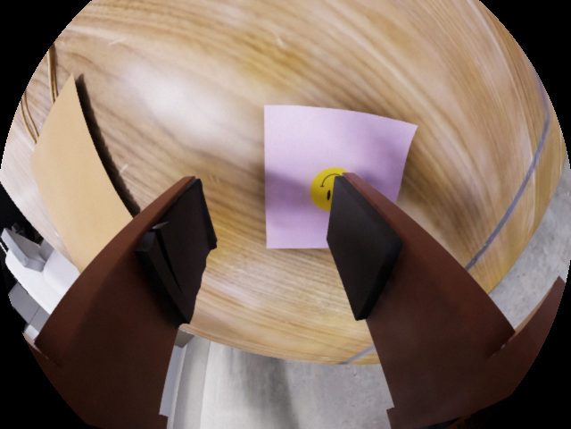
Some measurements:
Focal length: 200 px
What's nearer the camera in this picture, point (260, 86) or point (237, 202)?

Point (260, 86).

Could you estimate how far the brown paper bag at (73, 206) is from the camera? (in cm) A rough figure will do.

9 cm.

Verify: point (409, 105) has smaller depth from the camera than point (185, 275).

Nope.

